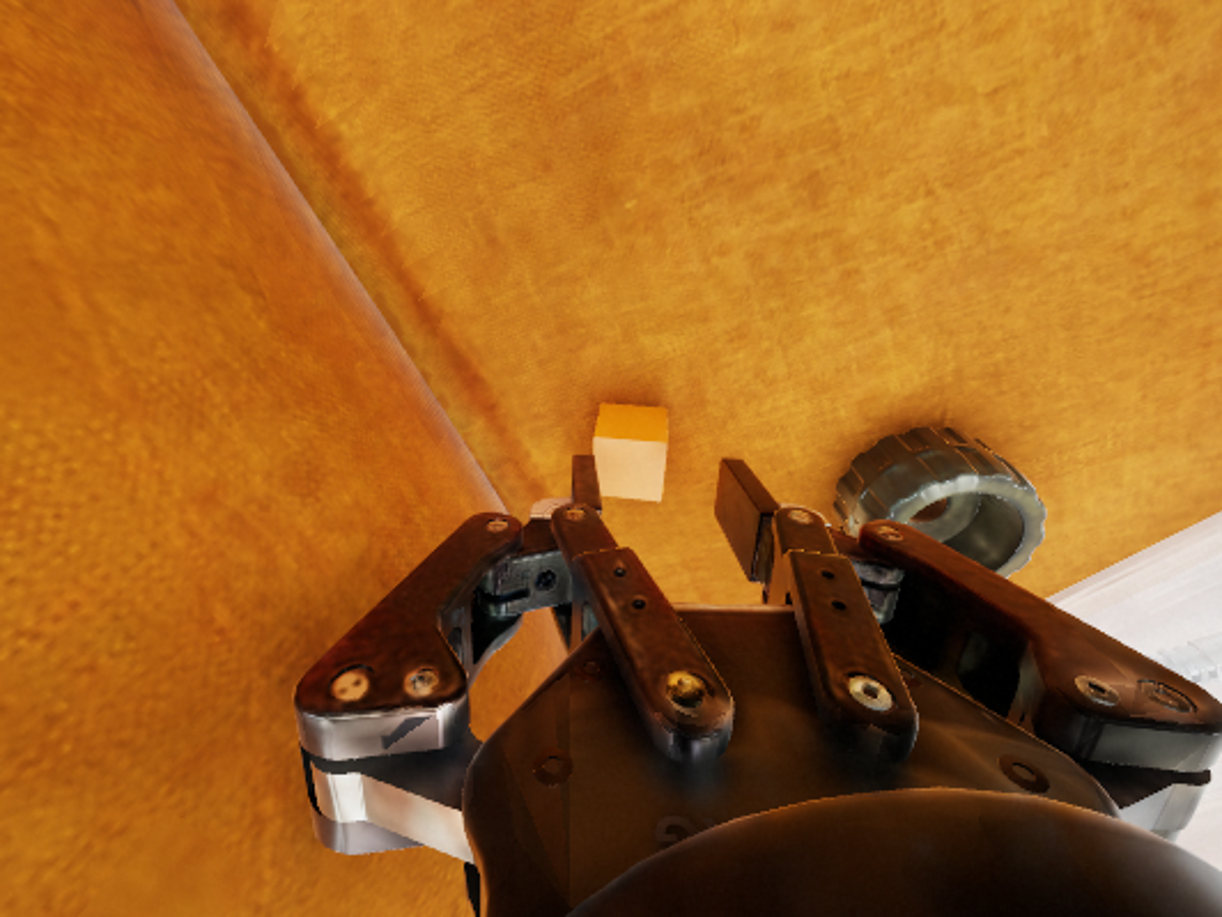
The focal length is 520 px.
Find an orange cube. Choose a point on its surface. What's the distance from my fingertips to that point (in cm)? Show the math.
Where the fingertips would meet: pixel (654, 485), depth ≈ 17.2 cm
Orange cube: pixel (625, 430), depth ≈ 18.1 cm
Ahead = object depth − fingertip depth = 18.1 − 17.2 = 0.9 cm
Right of the fingertips ≈ -0.8 cm
Down from the fingertips ≈ -1.7 cm
Straight-line distance = √(ahead² + right² + down²) = √(0.9² + (-0.8)² + (-1.7)²) = 2.1 cm
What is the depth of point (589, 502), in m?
0.135
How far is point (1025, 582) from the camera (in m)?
0.223
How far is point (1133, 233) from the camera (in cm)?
16.2
